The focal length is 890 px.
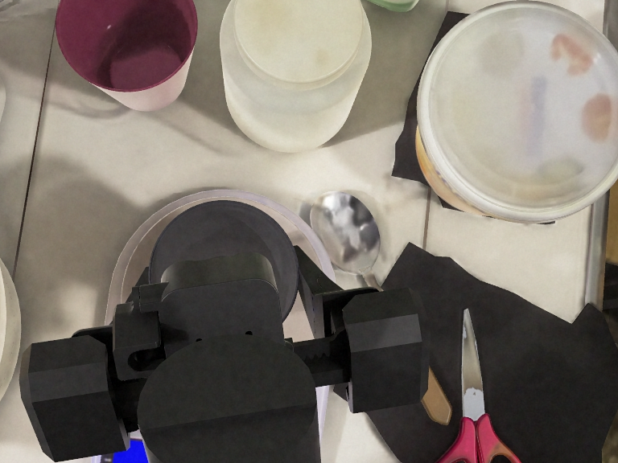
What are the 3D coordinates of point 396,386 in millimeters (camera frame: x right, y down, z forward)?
(42, 74, 422)

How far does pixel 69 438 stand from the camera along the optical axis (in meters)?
0.409

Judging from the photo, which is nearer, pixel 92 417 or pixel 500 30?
pixel 92 417

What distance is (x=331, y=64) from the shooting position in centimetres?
51.9

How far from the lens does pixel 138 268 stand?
24.53 inches

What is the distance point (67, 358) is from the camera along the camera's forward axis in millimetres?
397

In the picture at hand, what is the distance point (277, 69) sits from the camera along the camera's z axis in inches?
20.35

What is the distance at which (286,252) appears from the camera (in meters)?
0.482

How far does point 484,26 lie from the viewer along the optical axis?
0.575 metres

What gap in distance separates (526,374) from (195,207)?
1.029 feet

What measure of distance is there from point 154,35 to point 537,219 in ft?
1.031

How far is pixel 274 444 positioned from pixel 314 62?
0.298 metres

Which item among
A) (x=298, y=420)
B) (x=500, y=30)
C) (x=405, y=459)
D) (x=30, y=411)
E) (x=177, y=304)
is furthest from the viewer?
(x=405, y=459)

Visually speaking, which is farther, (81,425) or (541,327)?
(541,327)

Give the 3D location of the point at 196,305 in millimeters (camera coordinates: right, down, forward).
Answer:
(-44, 29, 351)

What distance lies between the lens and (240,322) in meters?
0.356

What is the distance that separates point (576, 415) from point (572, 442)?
0.020 metres
